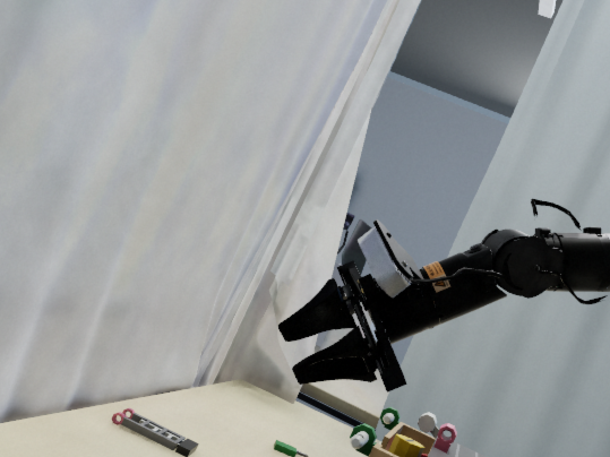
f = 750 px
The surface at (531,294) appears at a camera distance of 68 cm.
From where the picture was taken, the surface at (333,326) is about 74 cm away.
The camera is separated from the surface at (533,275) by 68 cm.
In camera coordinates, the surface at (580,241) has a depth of 69 cm.
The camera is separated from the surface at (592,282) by 69 cm.
